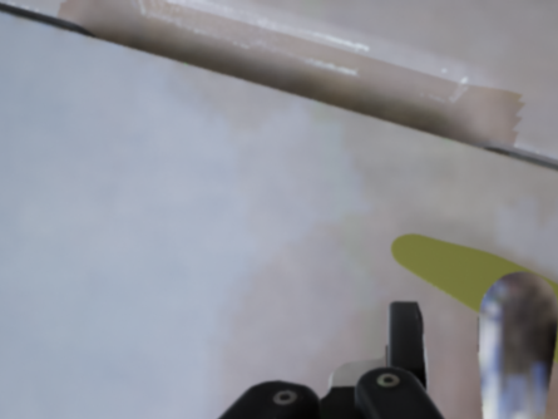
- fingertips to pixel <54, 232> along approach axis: 55 millimeters
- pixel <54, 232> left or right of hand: left
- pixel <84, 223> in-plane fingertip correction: 127 millimeters left and 12 millimeters up
